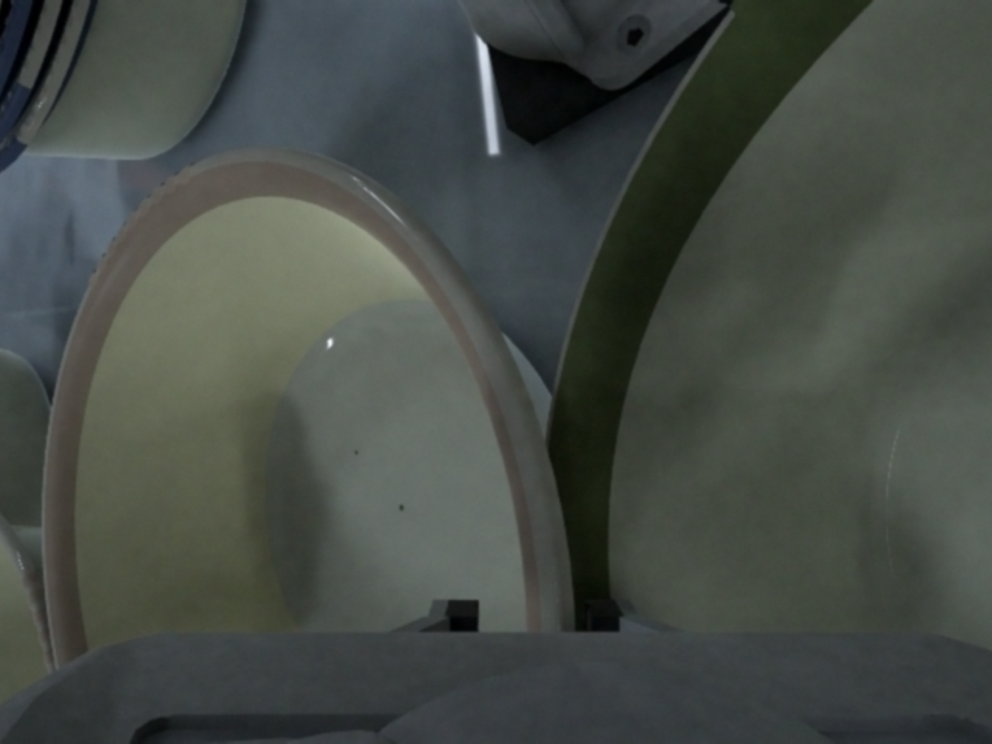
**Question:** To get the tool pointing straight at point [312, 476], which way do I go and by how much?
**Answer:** Left 0.139 m, up 0.011 m.

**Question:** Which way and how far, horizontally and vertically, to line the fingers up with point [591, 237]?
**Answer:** Right 0.039 m, up 0.152 m.

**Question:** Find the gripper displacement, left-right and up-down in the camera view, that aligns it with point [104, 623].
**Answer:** Left 0.248 m, down 0.069 m.

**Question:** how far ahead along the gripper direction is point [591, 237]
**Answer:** 0.114 m.

